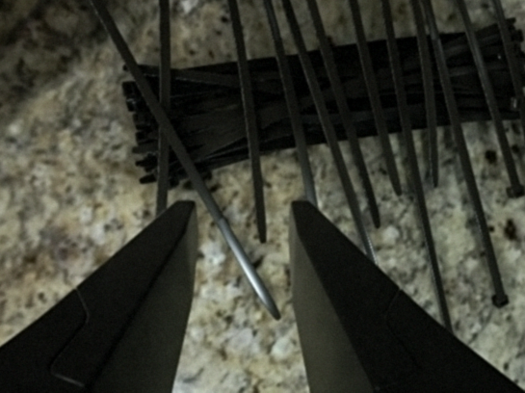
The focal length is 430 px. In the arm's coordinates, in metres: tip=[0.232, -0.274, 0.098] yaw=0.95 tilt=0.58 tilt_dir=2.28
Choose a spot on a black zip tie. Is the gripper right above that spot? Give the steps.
Black zip tie: at (237, 33)
Spot straight below the gripper: (213, 205)
Error right in the image ≈ 0.011 m
Error up in the image ≈ 0.079 m
Image right, in the arm's axes = (cos(yaw), sin(yaw)) = (cos(0.95), sin(0.95)) = (0.582, 0.813)
Image up, in the arm's axes = (-sin(yaw), cos(yaw)) = (-0.813, 0.582)
Move = error right × image right + error up × image up = 0.011 × (0.582, 0.813) + 0.079 × (-0.813, 0.582) = (-0.058, 0.055) m
Goal = tip + move = (0.232, -0.274) + (-0.058, 0.055) = (0.174, -0.219) m
Distance to move = √((-0.058)² + 0.055²) = 0.080 m
Lined up (within 0.02 m)? 0.080 ≥ 0.02, so no
